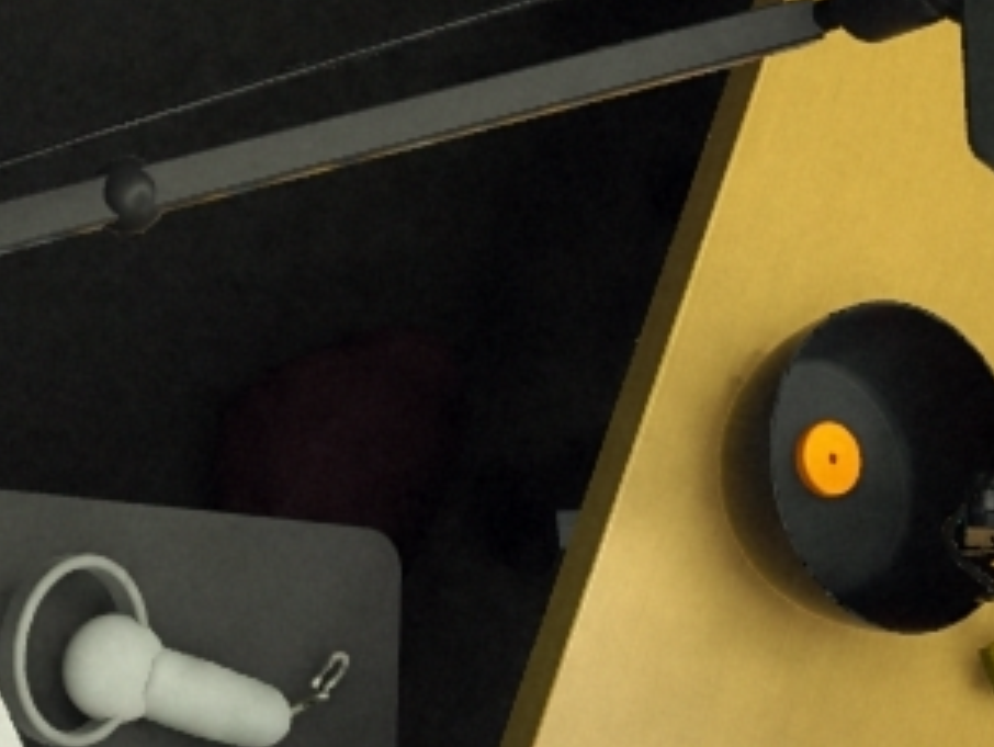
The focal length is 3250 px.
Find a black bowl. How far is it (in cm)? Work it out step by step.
Position in the image: (817, 564)
Opposite edges: (837, 624), (890, 299)
Size in the image = sqrt((890 - 837)^2 + (624 - 299)^2) = 329 px
Real size ≈ 17.3 cm
Distance = focal length * real size / size in the image = 3250 * 17.3 / 329 = 170.9 cm
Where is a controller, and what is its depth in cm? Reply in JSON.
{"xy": [110, 686], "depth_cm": 153.4}
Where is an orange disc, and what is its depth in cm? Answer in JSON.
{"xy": [817, 465], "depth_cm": 168.6}
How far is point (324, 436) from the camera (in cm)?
254.5
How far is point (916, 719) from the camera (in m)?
1.711
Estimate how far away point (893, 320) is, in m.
1.679
